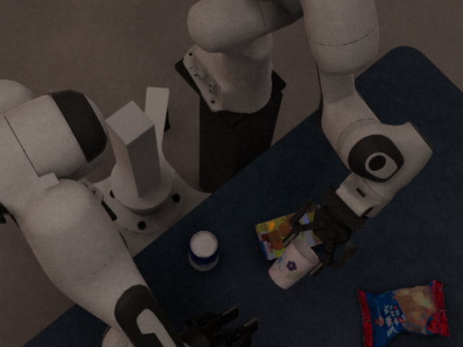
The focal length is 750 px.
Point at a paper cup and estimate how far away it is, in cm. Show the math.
Position in the image: (302, 263)
Edge pixels: (274, 281), (309, 247)
Apparent span = √((309 - 274)² + (281 - 247)²) = 49 px
Physical span ≈ 10.2 cm
Depth = focal length × physical span / apparent span = 750 × 10.2 / 49 = 156.1 cm
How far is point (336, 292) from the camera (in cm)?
163.6
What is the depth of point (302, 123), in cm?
176.5
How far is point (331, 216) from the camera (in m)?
1.407
